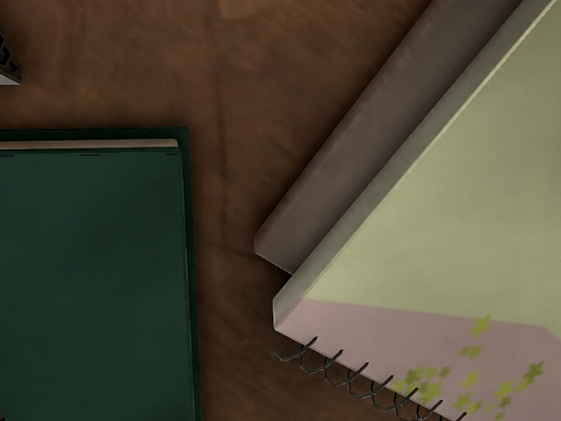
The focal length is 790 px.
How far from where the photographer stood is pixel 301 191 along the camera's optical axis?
210 millimetres

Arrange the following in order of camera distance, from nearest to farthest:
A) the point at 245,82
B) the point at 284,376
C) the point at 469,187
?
the point at 469,187, the point at 245,82, the point at 284,376

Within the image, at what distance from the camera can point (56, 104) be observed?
21.3cm

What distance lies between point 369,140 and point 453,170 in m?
0.03

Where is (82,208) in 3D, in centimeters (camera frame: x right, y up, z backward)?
(-4.9, 0.1, -19.7)

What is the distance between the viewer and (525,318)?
0.20 m

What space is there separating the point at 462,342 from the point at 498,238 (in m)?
0.03

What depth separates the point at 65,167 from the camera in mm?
193

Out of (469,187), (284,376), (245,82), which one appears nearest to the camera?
(469,187)

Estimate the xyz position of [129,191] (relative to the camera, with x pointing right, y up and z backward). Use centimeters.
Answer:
(-3.7, 0.5, -19.6)

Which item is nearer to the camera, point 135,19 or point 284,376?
point 135,19

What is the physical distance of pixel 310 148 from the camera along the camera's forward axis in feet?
0.72

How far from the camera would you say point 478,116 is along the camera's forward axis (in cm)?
18.6

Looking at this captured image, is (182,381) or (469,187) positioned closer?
(469,187)

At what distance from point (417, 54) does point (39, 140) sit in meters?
0.10

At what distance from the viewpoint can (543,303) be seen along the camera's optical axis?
0.662 feet

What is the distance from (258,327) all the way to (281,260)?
30 mm

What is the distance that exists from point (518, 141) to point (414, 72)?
0.03 metres

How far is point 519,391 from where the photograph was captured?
21.0cm

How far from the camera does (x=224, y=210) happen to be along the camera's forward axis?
0.22 meters

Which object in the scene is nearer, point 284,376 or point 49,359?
point 49,359

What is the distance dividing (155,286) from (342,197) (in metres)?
0.05

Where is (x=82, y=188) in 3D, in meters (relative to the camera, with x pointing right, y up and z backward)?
(-0.049, 0.005, -0.195)
